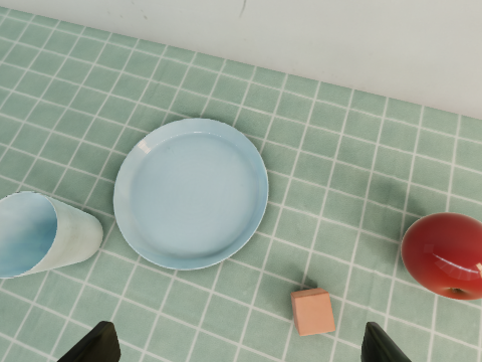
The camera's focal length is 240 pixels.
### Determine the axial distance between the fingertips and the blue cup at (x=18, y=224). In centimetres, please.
14.5 centimetres

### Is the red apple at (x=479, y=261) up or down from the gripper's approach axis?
down

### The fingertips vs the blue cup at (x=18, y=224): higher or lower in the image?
lower

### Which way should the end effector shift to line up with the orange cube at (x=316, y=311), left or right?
right

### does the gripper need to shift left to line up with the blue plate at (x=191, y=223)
yes

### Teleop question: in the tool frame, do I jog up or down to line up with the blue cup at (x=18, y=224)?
down

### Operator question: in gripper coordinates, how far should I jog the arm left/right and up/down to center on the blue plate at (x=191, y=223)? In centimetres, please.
left: 6.7 centimetres, down: 5.1 centimetres

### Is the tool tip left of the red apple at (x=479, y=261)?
yes

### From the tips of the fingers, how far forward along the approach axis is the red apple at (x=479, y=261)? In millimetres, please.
94 millimetres

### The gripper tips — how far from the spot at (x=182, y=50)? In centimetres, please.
38.2 centimetres

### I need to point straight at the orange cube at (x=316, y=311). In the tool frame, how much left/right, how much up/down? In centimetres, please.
right: 6.7 centimetres, down: 10.2 centimetres

